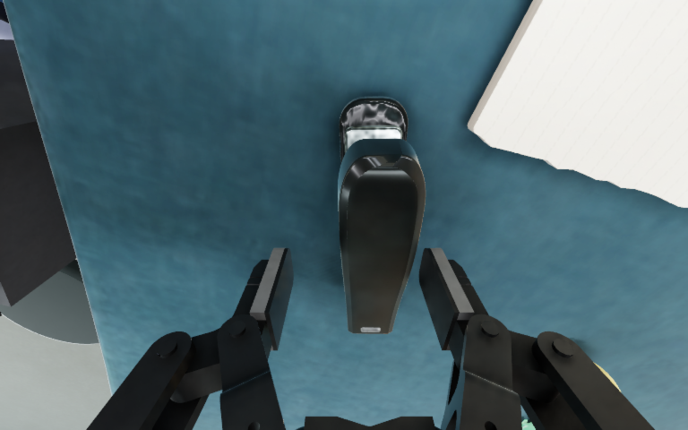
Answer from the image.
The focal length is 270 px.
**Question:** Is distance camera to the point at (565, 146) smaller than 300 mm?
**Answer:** Yes.

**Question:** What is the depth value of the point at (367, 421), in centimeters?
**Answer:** Approx. 29.1 cm.

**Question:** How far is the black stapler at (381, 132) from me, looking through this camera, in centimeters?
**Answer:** Approx. 11.9 cm.

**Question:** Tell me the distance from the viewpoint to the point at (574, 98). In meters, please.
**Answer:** Approx. 0.109 m.

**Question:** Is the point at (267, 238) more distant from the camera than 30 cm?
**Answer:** No.

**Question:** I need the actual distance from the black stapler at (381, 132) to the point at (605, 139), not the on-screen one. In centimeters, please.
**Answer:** Approx. 9.9 cm.

